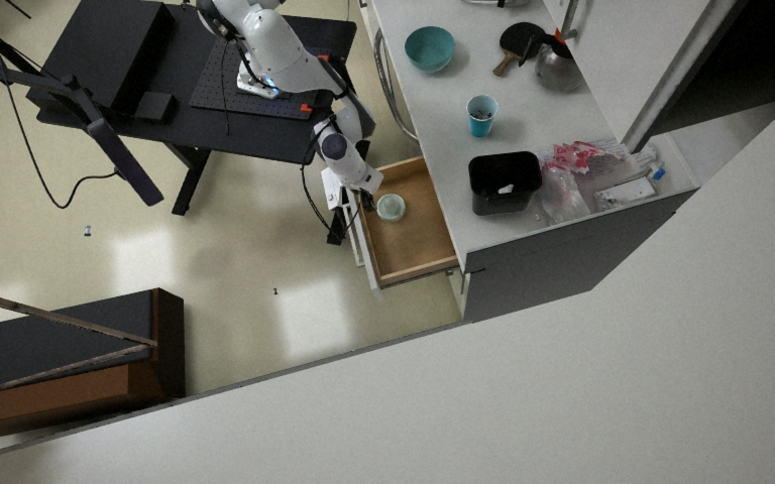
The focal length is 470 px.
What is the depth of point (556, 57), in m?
1.44
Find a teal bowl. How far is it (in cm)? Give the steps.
Location: (431, 51)
Edges: (404, 49), (453, 49)
Apparent size = 453 − 404 = 49 px
True size ≈ 17.0 cm
Depth = focal length × true size ÷ apparent size = 470 × 17.0 ÷ 49 = 163.1 cm
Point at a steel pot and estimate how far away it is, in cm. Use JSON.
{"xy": [562, 69], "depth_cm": 144.3}
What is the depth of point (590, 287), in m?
2.08
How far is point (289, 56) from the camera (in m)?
1.05
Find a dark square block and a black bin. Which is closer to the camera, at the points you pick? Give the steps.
Dark square block: at (151, 102), depth ≈ 165.0 cm
Black bin: at (497, 177), depth ≈ 140.2 cm
Compare the depths: 140.2 < 165.0
Answer: black bin
